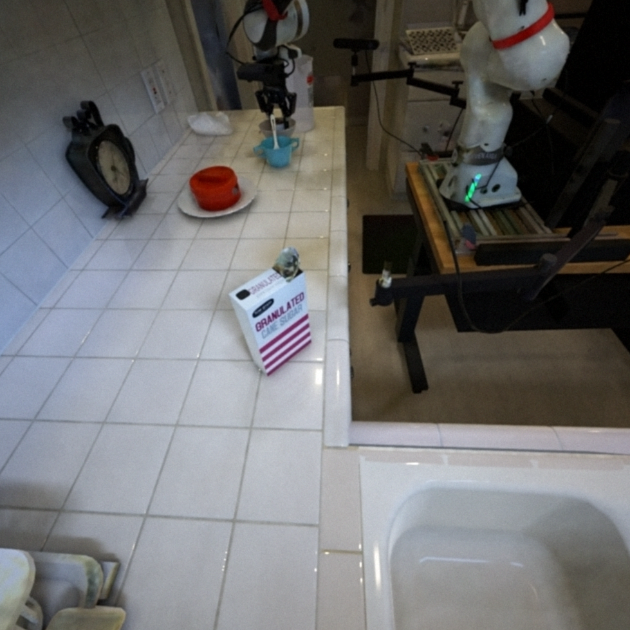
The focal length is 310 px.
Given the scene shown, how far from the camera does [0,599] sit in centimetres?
24.6

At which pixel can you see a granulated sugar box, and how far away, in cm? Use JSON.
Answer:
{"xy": [278, 291], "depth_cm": 39.8}

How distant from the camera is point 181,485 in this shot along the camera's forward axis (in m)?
0.409

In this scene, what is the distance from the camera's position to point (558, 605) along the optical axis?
45.0 centimetres

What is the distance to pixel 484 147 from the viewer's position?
806 millimetres

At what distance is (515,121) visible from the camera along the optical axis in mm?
989

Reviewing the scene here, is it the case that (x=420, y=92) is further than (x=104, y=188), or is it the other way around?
(x=420, y=92)

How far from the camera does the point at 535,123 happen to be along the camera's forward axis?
35.38 inches

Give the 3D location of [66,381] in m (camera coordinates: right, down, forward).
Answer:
(-0.409, 0.110, 0.517)

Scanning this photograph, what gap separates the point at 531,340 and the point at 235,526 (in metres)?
1.730

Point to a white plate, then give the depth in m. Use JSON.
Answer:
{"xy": [246, 190], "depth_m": 0.856}

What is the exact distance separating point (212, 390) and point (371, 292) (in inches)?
59.05

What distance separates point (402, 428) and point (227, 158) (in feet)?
3.259

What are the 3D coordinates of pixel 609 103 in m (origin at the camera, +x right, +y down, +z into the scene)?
(0.611, -0.438, 0.639)

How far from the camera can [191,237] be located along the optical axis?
75.8cm

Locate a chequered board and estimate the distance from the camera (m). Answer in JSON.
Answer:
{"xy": [434, 37], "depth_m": 1.855}

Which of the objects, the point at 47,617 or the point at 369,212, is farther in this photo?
the point at 369,212

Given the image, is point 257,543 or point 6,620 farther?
point 257,543

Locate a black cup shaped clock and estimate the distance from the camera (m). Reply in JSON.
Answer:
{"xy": [113, 152], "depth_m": 0.767}

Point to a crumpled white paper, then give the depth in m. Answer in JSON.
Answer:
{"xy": [197, 123], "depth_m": 1.145}

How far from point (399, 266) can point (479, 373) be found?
2.676 ft

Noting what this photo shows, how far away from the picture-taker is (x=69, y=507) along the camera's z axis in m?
0.400

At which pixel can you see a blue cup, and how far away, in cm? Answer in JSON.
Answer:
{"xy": [270, 154], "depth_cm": 92.8}
